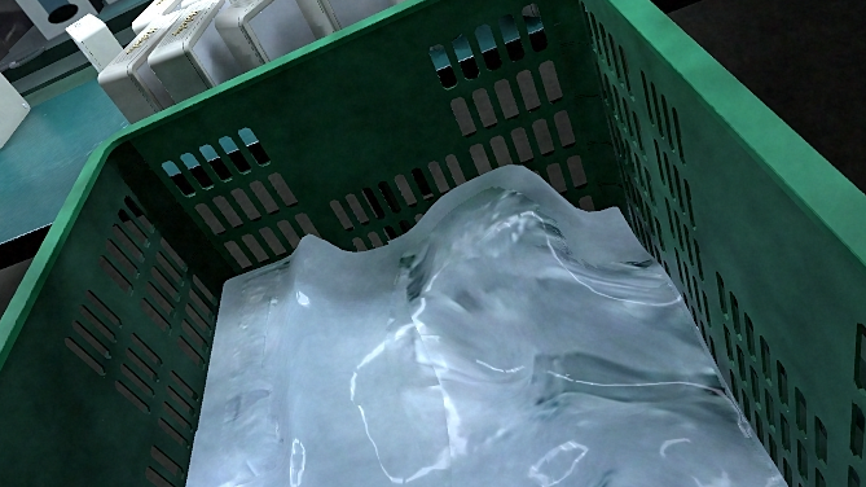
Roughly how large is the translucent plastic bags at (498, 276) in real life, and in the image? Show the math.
Actual span ≈ 25.0 cm
Edge pixels: (407, 305), (634, 235)
Span in the image = sqrt((634 - 407)^2 + (305 - 235)^2) = 238 px
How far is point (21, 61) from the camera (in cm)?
142.9
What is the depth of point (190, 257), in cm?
70.7
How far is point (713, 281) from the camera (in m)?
0.45
